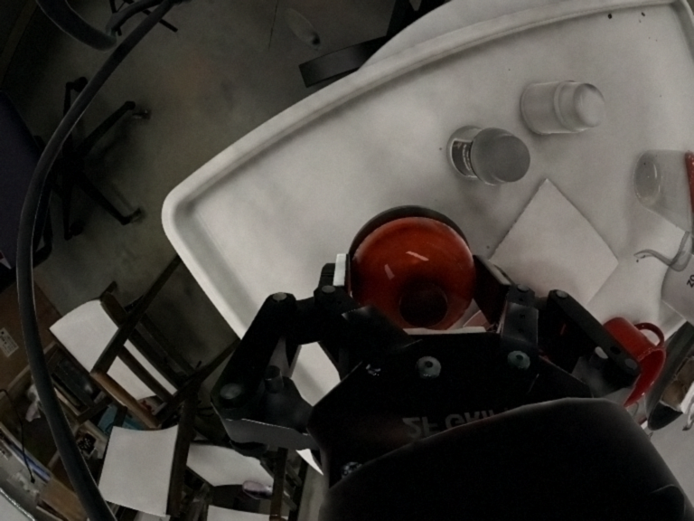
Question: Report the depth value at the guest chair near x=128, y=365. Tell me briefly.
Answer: Somewhere near 62.3cm.

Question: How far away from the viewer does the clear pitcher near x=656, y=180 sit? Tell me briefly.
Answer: 17.0cm, roughly.

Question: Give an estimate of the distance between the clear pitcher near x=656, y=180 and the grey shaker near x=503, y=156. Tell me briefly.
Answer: I'd say 19.4cm.

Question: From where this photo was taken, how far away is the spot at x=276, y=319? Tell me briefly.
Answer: About 10.2cm from the camera.

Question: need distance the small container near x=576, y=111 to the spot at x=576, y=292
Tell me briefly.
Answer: About 19.7cm, straight-line.

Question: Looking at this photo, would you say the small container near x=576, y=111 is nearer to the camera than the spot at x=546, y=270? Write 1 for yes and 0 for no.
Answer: 1

